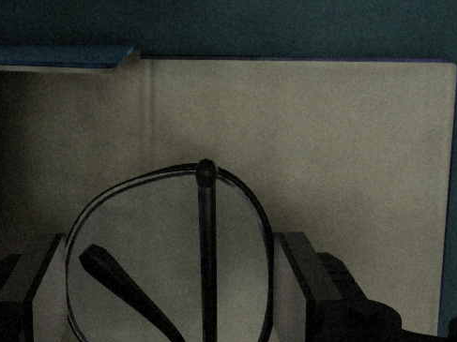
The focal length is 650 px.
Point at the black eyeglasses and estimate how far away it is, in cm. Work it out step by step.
Location: (220, 293)
Opposite edges: (65, 259), (273, 259)
Size in pixels = 273 - 65 = 208 px
Real size ≈ 4.8 cm
Depth = focal length · real size / size in pixels = 650 · 4.8 / 208 = 15.0 cm
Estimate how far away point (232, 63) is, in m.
0.175
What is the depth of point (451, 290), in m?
0.187
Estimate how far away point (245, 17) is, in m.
0.176
